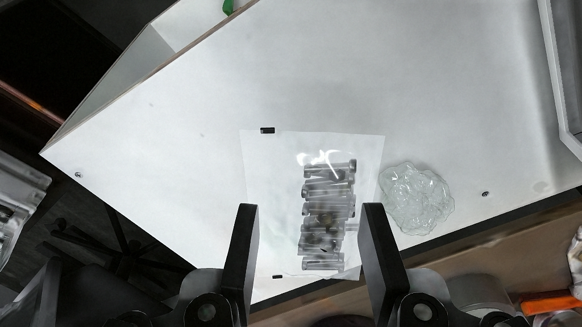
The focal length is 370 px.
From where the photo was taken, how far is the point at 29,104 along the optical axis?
74.1 cm

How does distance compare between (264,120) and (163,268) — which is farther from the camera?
(163,268)

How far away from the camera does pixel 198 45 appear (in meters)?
0.252

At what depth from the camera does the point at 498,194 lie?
348 mm

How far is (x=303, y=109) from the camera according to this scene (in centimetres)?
28.6

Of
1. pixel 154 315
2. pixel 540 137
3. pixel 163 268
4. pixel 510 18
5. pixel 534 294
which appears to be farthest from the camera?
pixel 163 268

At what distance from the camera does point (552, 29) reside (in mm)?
237

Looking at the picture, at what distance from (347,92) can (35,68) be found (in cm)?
82.7

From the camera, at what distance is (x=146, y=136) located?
0.987ft

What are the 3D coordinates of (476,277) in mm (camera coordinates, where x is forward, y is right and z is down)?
(557, 280, 173)

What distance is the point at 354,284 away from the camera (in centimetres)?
59.8

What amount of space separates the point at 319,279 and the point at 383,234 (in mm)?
335

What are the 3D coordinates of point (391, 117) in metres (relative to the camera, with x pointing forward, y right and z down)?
(0.291, 0.080, -0.037)

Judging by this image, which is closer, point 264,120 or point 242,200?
point 264,120

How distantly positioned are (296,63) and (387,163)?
0.406ft

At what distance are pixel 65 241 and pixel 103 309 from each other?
2.172 feet

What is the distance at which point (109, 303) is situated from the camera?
3.677ft
